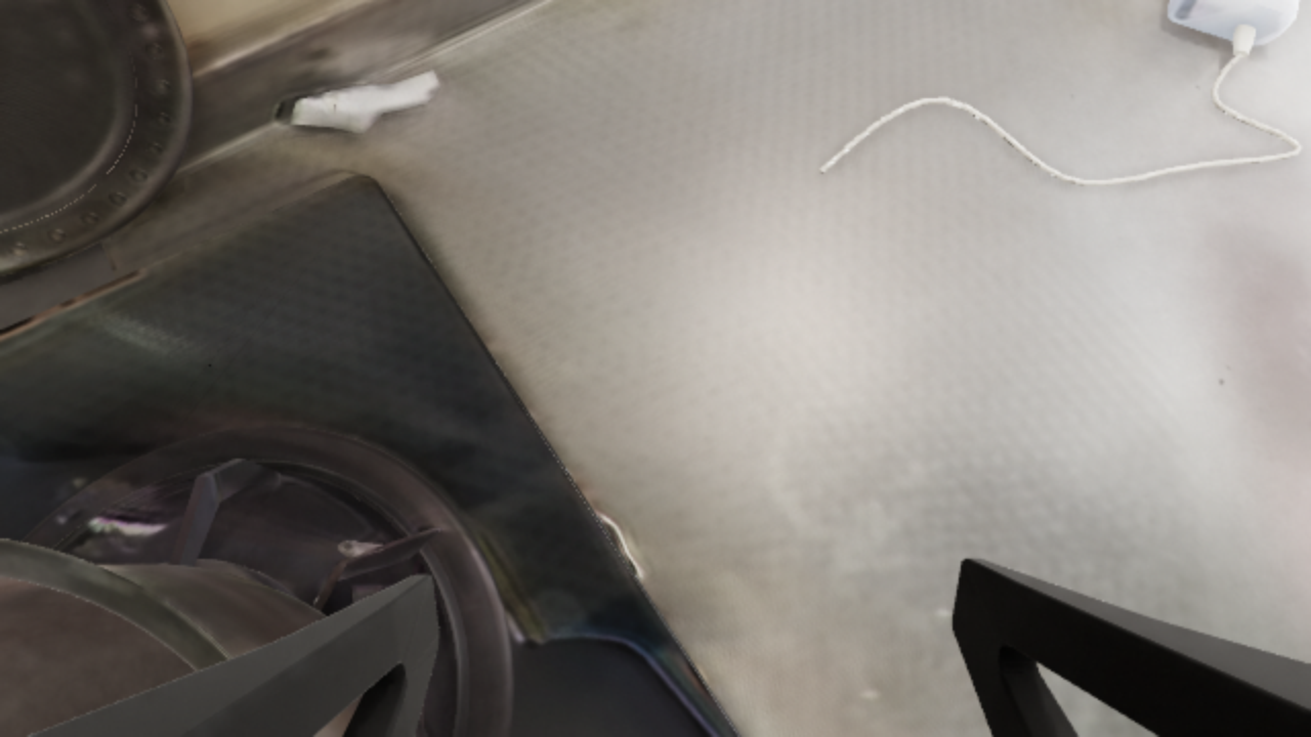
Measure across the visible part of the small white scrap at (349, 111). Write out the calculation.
Actual size ≈ 8.4 cm
Endpoints: (291, 123), (433, 95)
Apparent size = sqrt((433 - 291)^2 + (123 - 95)^2) = 145 px
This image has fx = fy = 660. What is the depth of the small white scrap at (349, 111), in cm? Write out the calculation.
Distance = focal length * actual size / apparent size = 660 * 8.4 / 145 = 38.2 cm
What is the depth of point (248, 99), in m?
0.38
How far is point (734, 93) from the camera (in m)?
0.42
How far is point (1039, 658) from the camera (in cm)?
8.8
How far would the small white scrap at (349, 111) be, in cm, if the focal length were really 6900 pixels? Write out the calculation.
Distance = focal length * actual size / apparent size = 6900 * 8.4 / 145 = 399.7 cm
